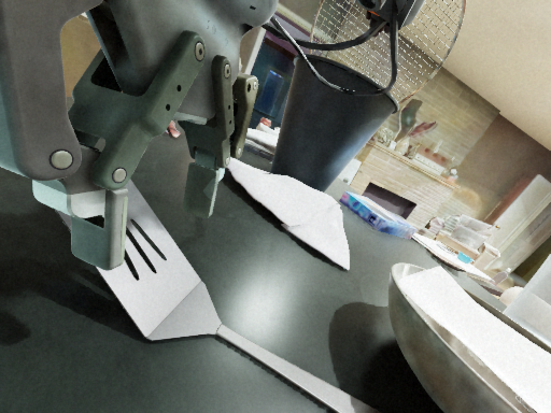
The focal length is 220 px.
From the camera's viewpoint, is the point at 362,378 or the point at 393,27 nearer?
the point at 393,27

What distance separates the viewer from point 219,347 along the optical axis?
0.431 feet

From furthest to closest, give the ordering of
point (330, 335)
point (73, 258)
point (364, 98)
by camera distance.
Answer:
point (364, 98), point (330, 335), point (73, 258)

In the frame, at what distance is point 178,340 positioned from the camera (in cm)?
12.5

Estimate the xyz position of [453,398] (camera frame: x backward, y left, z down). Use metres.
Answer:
(-0.127, -0.102, 0.110)

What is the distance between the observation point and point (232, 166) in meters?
0.40

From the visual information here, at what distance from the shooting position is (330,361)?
156 mm

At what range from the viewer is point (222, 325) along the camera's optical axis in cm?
14.1

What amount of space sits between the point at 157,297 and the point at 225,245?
0.310 feet

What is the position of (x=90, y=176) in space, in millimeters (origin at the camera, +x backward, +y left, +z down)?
(-74, 61, -10)

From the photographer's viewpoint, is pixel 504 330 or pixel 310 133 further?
pixel 310 133

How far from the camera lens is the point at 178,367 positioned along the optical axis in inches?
4.48

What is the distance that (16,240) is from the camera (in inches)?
5.35

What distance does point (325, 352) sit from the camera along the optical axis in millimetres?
162

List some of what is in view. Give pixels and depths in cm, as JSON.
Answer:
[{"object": "white napkin", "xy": [531, 383], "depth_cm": 15.3}, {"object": "blue flat box", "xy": [351, 199], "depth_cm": 63.9}, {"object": "silver spatula", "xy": [177, 292], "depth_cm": 14.5}]

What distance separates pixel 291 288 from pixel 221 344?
0.292 ft

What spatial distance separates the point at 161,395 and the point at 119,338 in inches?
1.41

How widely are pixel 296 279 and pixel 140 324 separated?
0.470 feet
